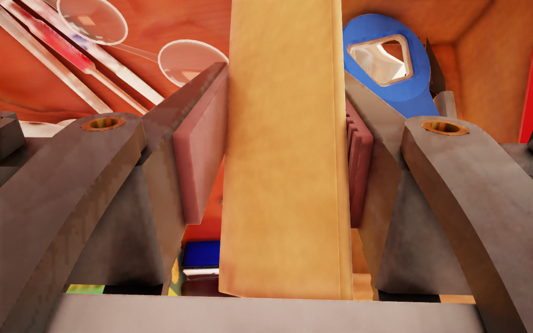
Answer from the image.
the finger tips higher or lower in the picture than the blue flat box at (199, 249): Higher.
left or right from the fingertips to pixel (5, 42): Left.
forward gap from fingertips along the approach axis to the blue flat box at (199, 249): 21 cm.
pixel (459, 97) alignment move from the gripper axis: Right 10 cm, down 1 cm.
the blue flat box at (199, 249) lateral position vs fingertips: Left 10 cm.
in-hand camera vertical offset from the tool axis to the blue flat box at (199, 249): Down 28 cm.
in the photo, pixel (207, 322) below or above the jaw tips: Below.
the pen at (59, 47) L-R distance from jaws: Left 15 cm.
